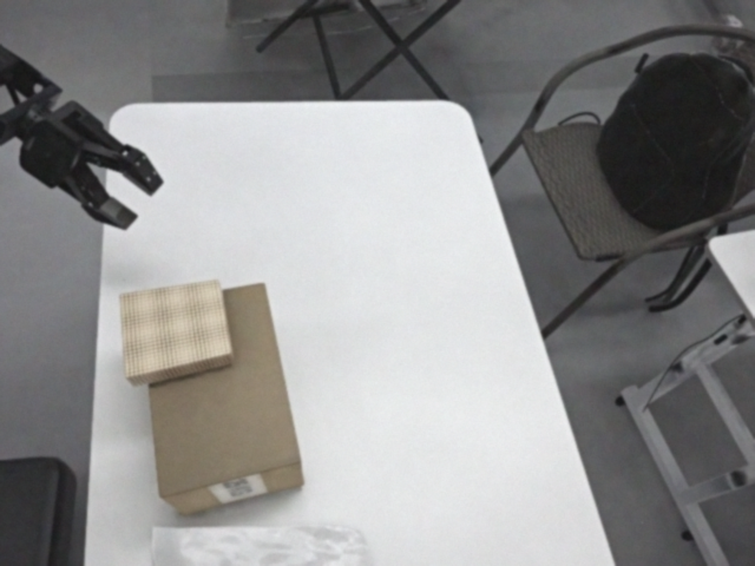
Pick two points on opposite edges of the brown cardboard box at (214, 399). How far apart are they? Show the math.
Real size ≈ 14.1 cm
Edge pixels: (151, 413), (286, 385)
Size in pixels = √((286 - 151)² + (413 - 385)²) = 138 px
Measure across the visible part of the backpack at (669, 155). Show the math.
Real size ≈ 40.0 cm
Edge pixels: (648, 227), (701, 50)
Size in pixels = √((701 - 648)² + (227 - 50)²) = 185 px
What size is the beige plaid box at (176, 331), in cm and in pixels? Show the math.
Real size ≈ 10.8 cm
Edge pixels: (122, 341), (227, 323)
Size in pixels = √((227 - 122)² + (341 - 323)²) = 107 px
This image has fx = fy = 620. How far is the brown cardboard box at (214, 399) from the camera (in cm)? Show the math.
Depth = focal length × real size / size in pixels = 620 × 14.1 / 138 = 63.3 cm
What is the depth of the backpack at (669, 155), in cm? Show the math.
Depth = focal length × real size / size in pixels = 620 × 40.0 / 185 = 134.1 cm
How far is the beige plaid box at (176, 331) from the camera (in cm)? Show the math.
Depth = focal length × real size / size in pixels = 620 × 10.8 / 107 = 62.6 cm
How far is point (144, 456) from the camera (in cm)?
72.2
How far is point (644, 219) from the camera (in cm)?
148.1
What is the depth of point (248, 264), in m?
0.87
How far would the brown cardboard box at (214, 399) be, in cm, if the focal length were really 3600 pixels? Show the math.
Depth = focal length × real size / size in pixels = 3600 × 14.1 / 138 = 367.8 cm
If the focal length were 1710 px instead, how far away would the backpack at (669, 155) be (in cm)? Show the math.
Depth = focal length × real size / size in pixels = 1710 × 40.0 / 185 = 369.7 cm
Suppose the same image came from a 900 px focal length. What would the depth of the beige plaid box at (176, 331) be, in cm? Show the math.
Depth = focal length × real size / size in pixels = 900 × 10.8 / 107 = 90.8 cm
